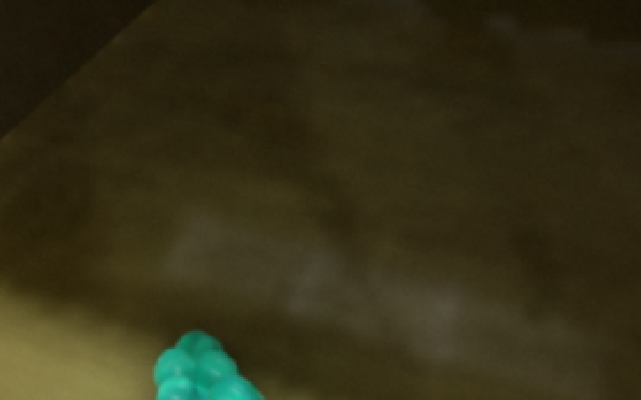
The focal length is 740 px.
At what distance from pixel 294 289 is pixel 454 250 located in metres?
0.052

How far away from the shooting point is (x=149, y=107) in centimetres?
27.1

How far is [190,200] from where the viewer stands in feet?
0.771

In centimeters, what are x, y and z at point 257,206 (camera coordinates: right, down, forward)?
(-2.0, 0.2, 23.7)

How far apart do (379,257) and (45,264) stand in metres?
0.099

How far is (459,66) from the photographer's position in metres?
0.313

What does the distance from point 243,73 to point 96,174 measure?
0.082 meters

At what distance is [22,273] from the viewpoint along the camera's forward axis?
205mm

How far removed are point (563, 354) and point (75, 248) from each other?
0.140 meters

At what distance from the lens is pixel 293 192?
24.4cm

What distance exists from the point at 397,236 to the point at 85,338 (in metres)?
0.099

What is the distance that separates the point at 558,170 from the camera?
26.6 centimetres

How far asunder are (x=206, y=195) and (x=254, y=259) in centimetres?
3.2

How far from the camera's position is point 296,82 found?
293 mm

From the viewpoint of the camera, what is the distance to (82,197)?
0.231 meters

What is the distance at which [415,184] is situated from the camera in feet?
0.829

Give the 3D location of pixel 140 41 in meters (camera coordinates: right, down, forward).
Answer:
(-0.076, -0.067, 0.305)

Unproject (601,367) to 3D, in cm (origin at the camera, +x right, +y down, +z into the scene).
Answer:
(7.3, 4.4, 20.5)
